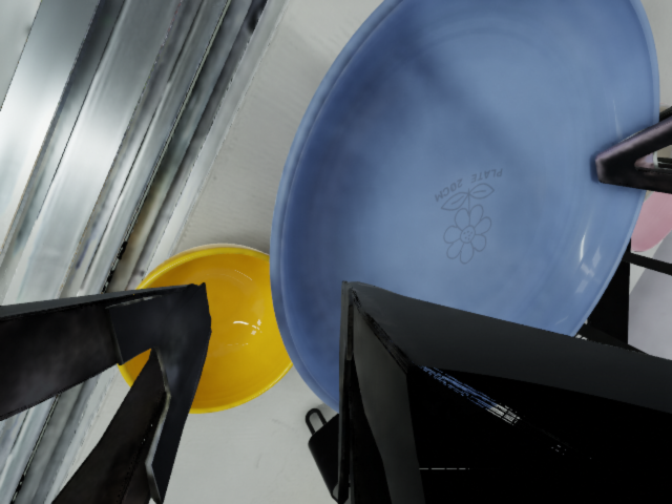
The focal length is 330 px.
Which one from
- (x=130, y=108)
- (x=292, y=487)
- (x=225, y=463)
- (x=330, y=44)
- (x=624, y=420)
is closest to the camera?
(x=624, y=420)

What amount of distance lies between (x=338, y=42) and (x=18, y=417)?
1.077 feet

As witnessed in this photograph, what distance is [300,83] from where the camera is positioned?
0.747 feet

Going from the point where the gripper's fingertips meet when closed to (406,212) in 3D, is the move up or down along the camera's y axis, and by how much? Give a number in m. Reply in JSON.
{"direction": "up", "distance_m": 0.032}

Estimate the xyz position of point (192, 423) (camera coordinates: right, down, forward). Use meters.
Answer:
(-0.120, 0.144, 0.273)

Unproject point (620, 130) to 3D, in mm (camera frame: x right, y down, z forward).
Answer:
(142, -61, 164)

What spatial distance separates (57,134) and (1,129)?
0.02 m

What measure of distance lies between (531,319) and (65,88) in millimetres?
285

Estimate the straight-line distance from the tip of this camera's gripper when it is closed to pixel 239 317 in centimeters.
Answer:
18.6

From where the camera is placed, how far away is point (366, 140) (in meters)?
0.12

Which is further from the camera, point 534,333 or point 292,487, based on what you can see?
point 292,487

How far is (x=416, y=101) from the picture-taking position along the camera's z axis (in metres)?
0.12

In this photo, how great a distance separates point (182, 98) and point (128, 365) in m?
0.15

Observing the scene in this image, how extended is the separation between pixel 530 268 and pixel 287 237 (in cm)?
15.4

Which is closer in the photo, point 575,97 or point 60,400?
point 575,97

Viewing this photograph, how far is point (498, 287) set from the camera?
0.18 meters

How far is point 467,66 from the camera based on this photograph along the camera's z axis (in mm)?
129

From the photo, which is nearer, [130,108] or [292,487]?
[130,108]

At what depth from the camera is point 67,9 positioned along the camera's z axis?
15.8 cm

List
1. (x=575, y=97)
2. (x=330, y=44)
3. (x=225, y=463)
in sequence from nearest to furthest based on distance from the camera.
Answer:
1. (x=575, y=97)
2. (x=330, y=44)
3. (x=225, y=463)

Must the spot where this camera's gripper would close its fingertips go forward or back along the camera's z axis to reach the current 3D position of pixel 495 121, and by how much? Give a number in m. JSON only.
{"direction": "forward", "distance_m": 0.063}

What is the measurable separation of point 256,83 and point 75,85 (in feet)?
0.32

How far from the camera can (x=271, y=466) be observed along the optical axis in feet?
1.08

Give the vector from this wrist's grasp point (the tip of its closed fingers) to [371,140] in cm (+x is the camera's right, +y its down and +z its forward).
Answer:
(2.8, -5.7, 4.1)

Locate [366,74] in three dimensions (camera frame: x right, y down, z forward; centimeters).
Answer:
(1.0, -5.9, 10.8)

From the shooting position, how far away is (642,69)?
14.2 cm

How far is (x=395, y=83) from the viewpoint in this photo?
118 mm
